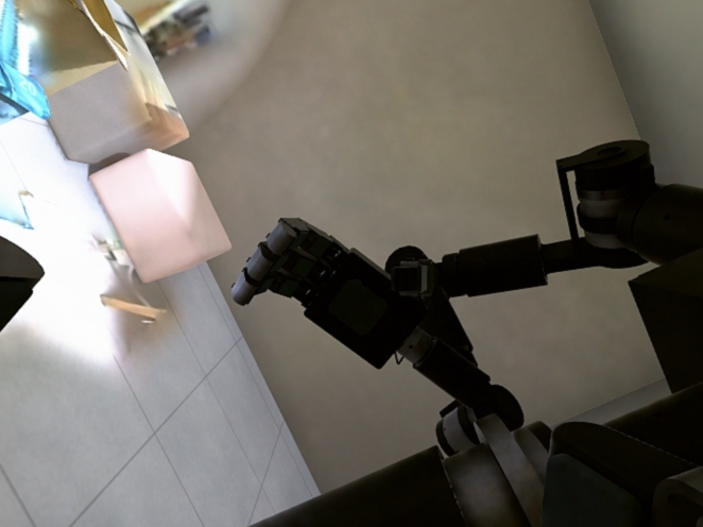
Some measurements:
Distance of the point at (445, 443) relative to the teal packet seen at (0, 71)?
1002 millimeters
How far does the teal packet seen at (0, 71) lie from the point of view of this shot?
911 millimeters
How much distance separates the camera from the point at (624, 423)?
293 millimeters
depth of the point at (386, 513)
268 millimeters
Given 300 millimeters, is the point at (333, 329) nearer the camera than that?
no
